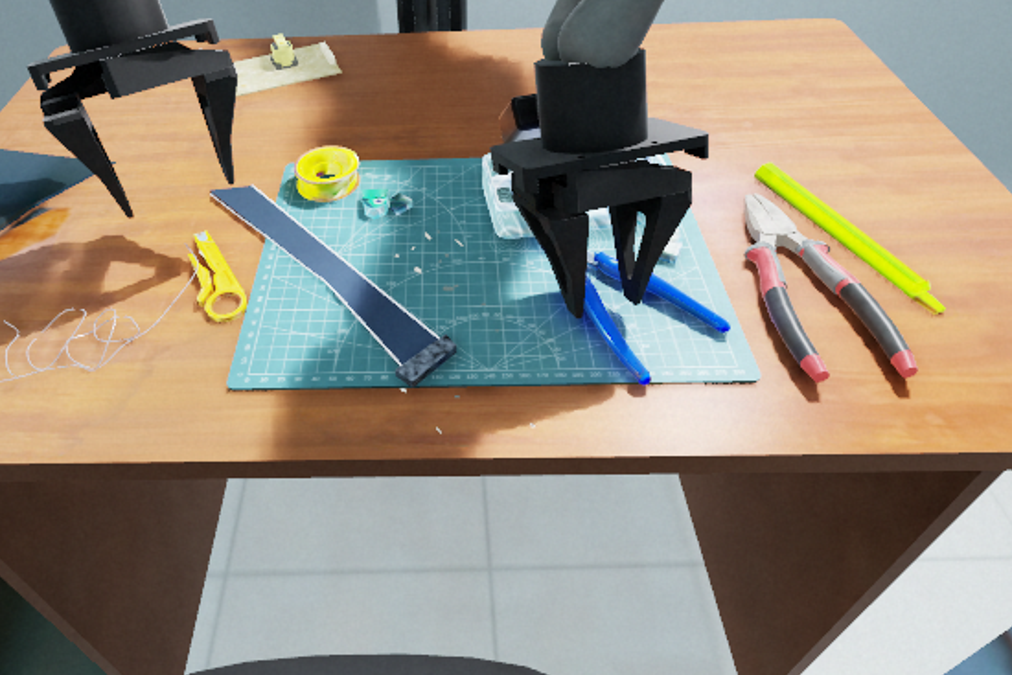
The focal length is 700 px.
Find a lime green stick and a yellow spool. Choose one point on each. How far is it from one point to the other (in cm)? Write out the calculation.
Lime green stick: at (784, 186), depth ~ 50.3 cm
Yellow spool: at (348, 181), depth ~ 52.2 cm
Offset in the image plane ~ 31.7 cm
Depth offset = 52.2 - 50.3 = 1.9 cm
Straight-line distance = sqrt(offset in the image plane**2 + depth offset**2) = sqrt(31.7**2 + 1.9**2) = 31.8 cm
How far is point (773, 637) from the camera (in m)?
0.819
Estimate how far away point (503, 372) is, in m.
0.398
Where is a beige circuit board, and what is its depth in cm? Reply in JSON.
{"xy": [293, 68], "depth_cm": 67.7}
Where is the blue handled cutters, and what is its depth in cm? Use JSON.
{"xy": [624, 352], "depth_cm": 39.3}
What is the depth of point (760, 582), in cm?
84.8
